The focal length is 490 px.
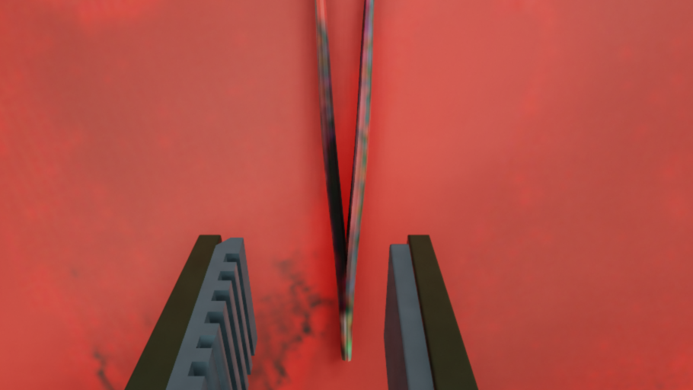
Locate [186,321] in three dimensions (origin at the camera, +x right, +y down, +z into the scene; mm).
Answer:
(-21, 16, 64)

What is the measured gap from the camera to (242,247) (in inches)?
3.08

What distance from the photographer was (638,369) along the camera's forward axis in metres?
0.138

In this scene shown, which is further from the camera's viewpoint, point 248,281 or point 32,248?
point 32,248

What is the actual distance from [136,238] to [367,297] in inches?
2.50

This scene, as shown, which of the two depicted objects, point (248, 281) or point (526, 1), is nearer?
point (248, 281)

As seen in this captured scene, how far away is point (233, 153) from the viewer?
0.411ft

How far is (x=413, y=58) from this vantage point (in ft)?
0.397

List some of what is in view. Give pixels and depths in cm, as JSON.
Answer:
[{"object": "tweezers", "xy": [347, 289], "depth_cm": 12.4}]

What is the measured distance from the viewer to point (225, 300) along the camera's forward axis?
70 mm

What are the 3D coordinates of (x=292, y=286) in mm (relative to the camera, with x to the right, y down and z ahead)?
(-15, 25, 132)

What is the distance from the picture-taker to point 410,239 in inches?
3.09

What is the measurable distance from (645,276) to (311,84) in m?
0.103

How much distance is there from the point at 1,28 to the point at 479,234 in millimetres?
130

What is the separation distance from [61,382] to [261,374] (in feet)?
0.184

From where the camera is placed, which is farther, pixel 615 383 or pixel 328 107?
pixel 615 383

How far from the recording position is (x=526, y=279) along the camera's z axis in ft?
0.434

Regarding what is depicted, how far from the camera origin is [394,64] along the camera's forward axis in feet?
0.398
